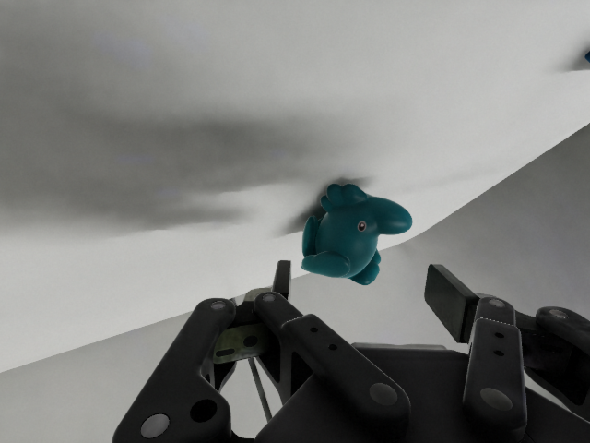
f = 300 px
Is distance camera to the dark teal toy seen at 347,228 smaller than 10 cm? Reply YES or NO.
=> NO.
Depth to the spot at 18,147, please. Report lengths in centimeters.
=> Around 8.5 cm.
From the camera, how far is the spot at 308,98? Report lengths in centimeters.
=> Around 11.1 cm.
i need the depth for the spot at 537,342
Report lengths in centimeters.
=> Around 10.6 cm.
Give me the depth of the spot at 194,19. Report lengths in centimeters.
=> Around 7.2 cm.
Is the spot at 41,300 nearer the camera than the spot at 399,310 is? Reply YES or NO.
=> YES.
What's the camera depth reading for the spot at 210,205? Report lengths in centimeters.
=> Around 15.3 cm.
